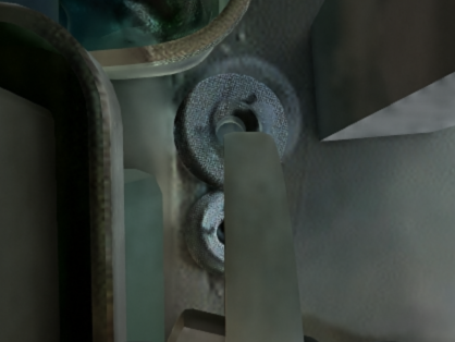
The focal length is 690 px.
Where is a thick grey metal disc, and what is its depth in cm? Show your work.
Position in the image: (201, 105)
Edge pixels: (177, 152), (279, 101)
Apparent size = sqrt((279 - 177)**2 + (152 - 101)**2) = 114 px
Physical size ~ 13.0 cm
Distance from the camera = focal length * physical size / apparent size = 690 * 13.0 / 114 = 78.7 cm
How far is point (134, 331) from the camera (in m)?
0.650
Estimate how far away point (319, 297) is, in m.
0.866
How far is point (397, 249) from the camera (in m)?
0.863
